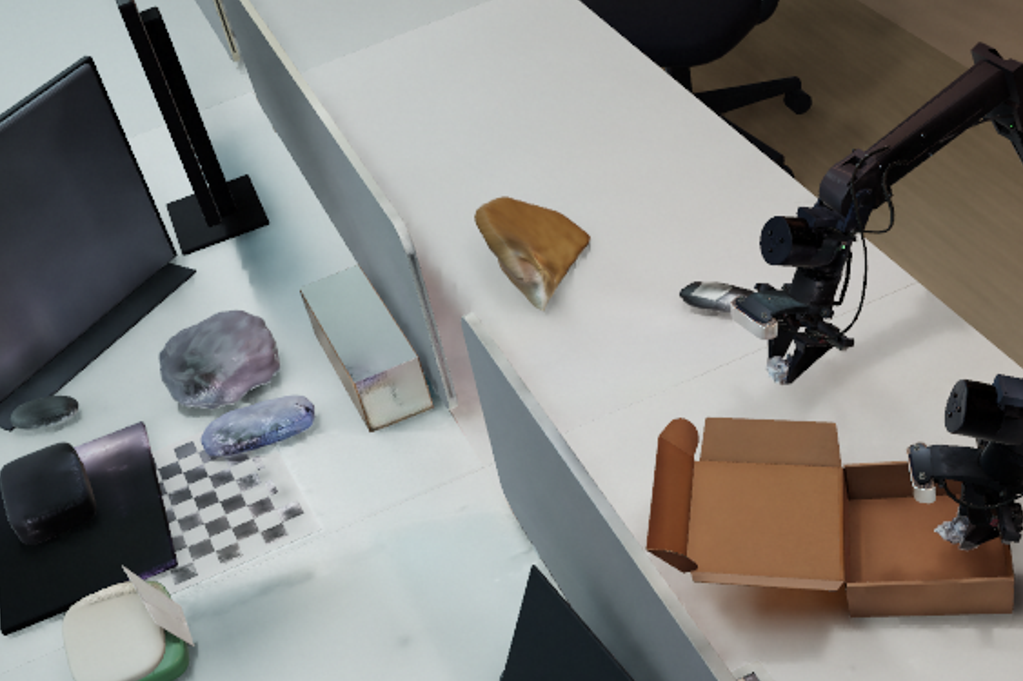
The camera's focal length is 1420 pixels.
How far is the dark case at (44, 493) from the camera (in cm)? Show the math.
True size ≈ 12.5 cm
Endpoints: (5, 509), (87, 477)
Size in pixels = √((87 - 5)² + (509 - 477)²) = 88 px
Depth = focal length · true size / size in pixels = 1420 · 12.5 / 88 = 201.7 cm
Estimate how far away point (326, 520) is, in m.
2.004
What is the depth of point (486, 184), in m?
2.554
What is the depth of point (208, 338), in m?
2.254
